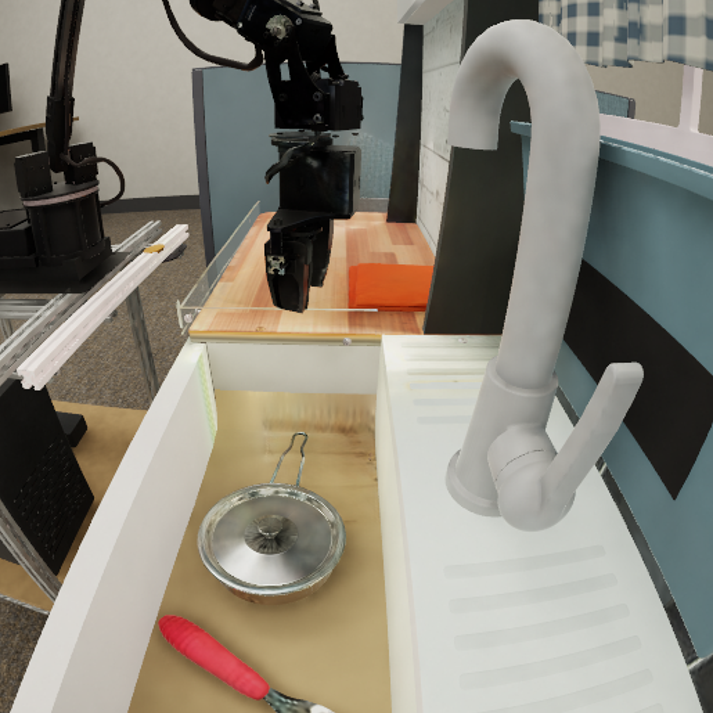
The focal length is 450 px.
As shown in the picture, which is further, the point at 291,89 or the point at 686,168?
the point at 291,89

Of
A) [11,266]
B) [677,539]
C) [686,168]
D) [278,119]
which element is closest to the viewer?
[686,168]

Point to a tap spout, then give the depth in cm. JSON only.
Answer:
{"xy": [540, 62], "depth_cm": 12.5}

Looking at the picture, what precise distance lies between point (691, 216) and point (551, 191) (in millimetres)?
52

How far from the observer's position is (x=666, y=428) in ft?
0.424

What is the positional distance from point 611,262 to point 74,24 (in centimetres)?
49.0

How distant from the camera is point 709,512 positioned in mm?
104

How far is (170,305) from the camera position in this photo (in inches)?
60.46

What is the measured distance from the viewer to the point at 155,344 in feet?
4.290

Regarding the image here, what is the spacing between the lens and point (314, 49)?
0.723ft

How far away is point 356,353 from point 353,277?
110 mm

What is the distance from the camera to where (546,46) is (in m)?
0.123

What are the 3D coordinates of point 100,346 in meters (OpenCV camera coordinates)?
(-0.817, -0.015, 1.273)

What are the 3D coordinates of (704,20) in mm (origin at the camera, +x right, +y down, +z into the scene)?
(137, -119, 98)

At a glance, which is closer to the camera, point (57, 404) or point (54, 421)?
point (54, 421)

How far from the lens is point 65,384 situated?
1.095 m

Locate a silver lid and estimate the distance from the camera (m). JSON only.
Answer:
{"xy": [306, 537], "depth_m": 0.275}

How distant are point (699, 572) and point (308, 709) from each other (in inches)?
8.00

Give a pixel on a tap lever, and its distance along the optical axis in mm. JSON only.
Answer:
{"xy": [542, 483], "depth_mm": 157}

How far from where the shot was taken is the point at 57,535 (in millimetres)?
481

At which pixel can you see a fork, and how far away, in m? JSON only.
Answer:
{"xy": [294, 710], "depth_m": 0.192}
